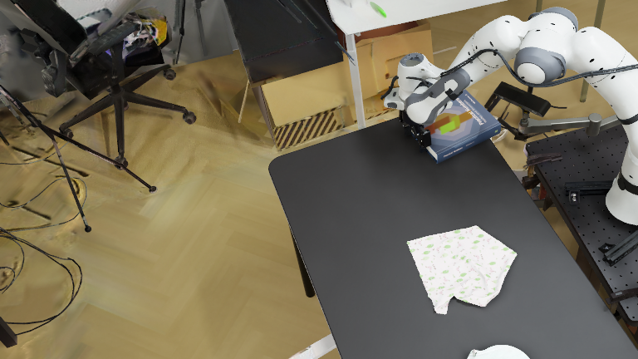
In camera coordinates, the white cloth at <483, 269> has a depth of 2.02 m.
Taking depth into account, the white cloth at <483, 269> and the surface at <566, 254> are 0.23 m apart.
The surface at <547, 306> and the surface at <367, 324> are 0.47 m apart.
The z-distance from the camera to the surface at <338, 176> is 2.32 m.
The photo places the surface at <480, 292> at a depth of 1.98 m.
